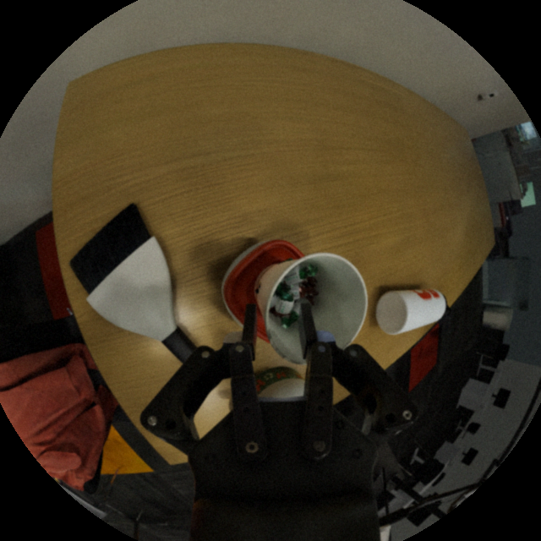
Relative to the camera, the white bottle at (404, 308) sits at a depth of 33cm.
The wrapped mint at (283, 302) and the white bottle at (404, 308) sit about 28cm from each other.
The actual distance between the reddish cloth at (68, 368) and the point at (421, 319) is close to 84cm.
